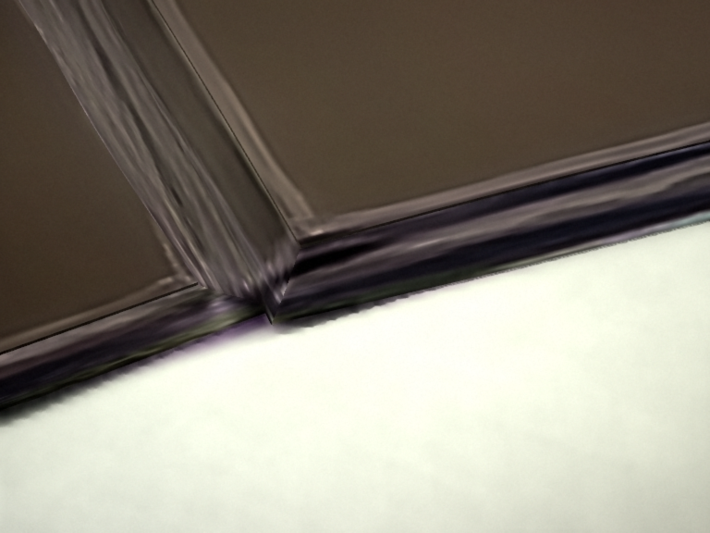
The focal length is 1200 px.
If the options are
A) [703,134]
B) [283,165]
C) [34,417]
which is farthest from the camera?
[703,134]

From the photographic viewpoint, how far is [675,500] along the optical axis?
24.9 centimetres

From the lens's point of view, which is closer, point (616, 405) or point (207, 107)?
point (616, 405)

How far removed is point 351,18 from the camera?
0.32 meters

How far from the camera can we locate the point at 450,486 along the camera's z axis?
9.67 inches

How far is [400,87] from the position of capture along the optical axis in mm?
303

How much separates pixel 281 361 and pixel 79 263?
4.8cm

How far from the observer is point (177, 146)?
0.975ft

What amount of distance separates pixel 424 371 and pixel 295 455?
0.04 metres

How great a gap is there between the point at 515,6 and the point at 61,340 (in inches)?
6.40

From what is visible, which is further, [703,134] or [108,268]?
[703,134]

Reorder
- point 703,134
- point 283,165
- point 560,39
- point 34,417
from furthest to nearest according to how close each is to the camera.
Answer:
point 560,39
point 703,134
point 283,165
point 34,417

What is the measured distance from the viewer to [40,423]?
245mm

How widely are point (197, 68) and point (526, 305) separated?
100mm

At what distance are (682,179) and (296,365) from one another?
0.362 feet

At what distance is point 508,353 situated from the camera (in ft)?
0.89

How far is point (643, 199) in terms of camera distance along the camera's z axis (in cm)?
29.5

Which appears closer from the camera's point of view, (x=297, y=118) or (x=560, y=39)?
(x=297, y=118)

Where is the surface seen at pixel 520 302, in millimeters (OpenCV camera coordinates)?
(39, 8, 280)

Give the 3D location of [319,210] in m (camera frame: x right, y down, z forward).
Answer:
(-0.008, -0.012, 0.267)

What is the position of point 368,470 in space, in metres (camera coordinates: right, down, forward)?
(0.003, 0.042, 0.246)

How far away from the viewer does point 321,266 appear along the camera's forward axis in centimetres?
26.4

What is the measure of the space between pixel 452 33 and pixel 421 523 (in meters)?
0.14
